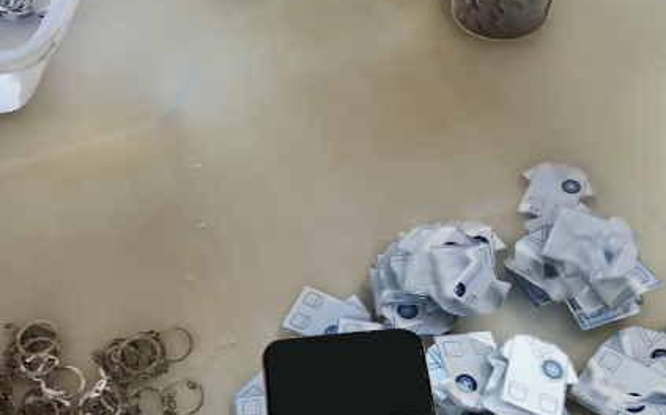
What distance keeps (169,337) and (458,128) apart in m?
0.255

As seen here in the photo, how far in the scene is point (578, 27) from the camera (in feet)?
2.643

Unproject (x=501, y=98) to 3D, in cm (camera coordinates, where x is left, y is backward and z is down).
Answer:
(-11.8, -75.9, -7.6)

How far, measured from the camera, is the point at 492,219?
2.260ft

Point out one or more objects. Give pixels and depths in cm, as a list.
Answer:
- white card (321, 308): 64.0 cm

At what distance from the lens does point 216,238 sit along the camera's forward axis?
68.0cm

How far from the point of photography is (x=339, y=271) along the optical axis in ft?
2.175

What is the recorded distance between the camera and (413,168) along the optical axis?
717 millimetres

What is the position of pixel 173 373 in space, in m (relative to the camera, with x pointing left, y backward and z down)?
(0.095, -0.615, 0.099)

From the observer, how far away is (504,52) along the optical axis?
789 millimetres

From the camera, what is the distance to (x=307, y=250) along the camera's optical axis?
2.209ft

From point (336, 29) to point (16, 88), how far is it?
24.4 cm

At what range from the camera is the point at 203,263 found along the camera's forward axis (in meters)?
0.667
